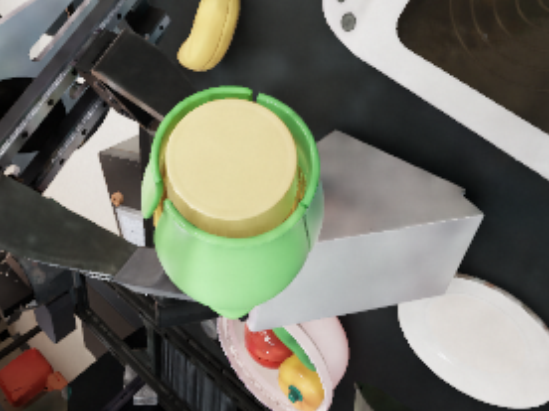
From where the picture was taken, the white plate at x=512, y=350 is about 0.350 meters away.
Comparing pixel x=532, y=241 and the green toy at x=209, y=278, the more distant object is pixel x=532, y=241.
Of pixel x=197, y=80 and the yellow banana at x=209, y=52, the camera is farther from pixel x=197, y=80.
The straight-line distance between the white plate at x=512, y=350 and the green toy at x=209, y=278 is 0.311 meters.
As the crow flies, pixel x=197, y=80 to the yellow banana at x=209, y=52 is 0.068 meters.
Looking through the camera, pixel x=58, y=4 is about 0.158 meters away.
